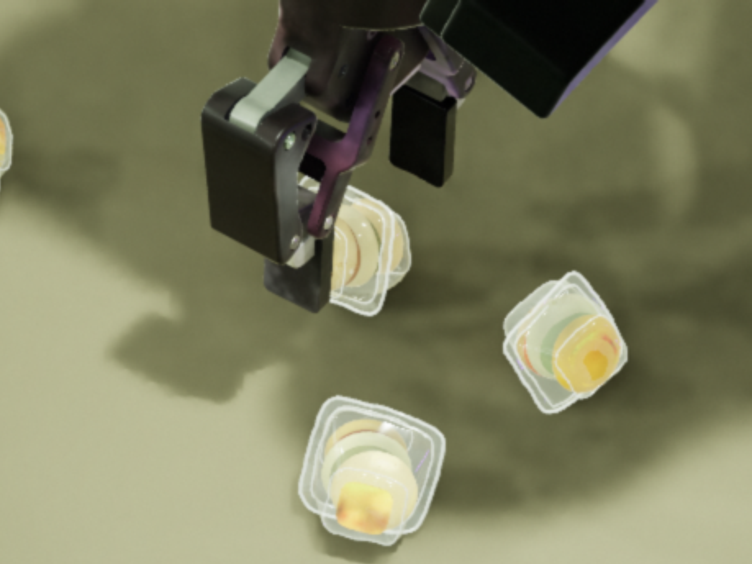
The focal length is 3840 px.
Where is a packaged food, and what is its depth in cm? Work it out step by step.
Pixel: (344, 469)
Edges: (352, 539), (388, 407)
Span in the image = √((388 − 352)² + (539 − 407)²) = 137 px
True span ≈ 4.2 cm
Distance from the camera = focal length × true span ÷ span in the image = 3840 × 4.2 ÷ 137 = 117.7 cm
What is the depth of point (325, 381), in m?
1.235
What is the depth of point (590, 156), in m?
1.310
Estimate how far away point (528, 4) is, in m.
1.055
